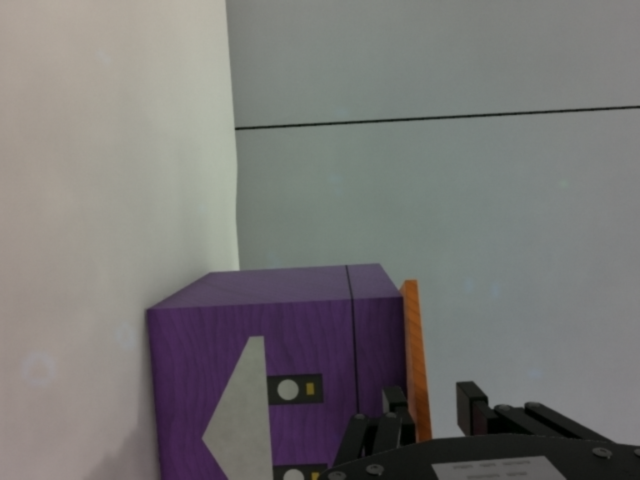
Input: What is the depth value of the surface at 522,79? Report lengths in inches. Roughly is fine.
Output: 18
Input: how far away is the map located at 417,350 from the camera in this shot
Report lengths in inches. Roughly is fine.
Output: 8
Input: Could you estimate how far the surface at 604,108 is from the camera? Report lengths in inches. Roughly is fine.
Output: 18
